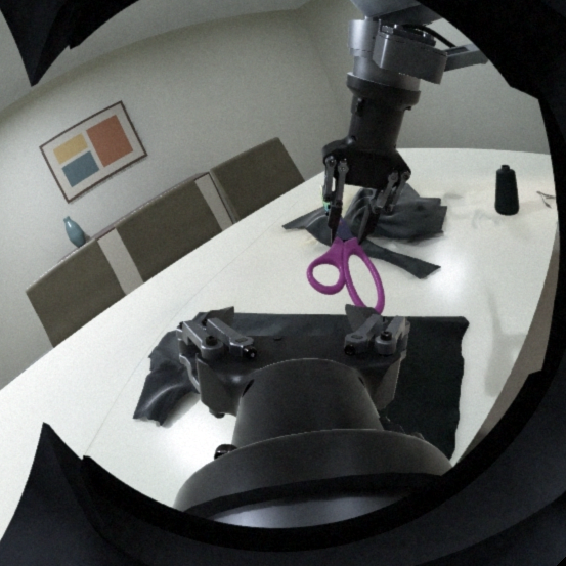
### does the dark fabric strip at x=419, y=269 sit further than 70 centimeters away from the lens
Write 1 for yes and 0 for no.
0

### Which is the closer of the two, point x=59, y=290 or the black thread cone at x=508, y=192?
It looks like the black thread cone at x=508, y=192 is nearer.

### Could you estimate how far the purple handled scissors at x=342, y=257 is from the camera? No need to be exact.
Looks like 33 centimeters.

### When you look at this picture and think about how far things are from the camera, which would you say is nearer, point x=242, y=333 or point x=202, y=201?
Point x=242, y=333 sits closer.

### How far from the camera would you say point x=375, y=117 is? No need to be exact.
21 centimeters from the camera.

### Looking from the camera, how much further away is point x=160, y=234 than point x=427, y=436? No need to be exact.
About 99 centimeters.

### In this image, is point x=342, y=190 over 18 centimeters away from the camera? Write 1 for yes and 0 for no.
1

